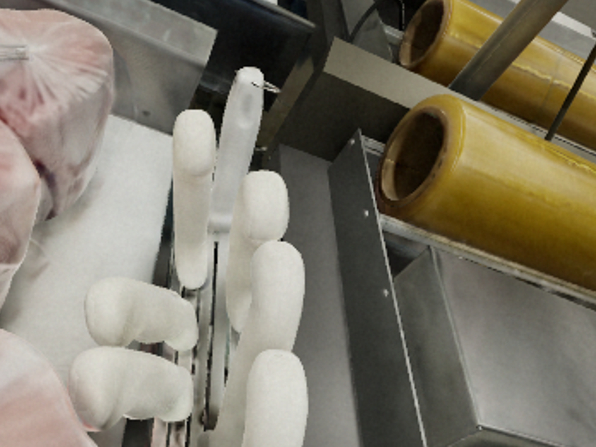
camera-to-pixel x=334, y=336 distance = 39.3 cm
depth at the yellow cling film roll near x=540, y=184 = 42.2 cm
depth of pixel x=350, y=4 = 74.7 cm
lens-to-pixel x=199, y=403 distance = 31.7 cm
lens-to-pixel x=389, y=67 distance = 48.0 cm
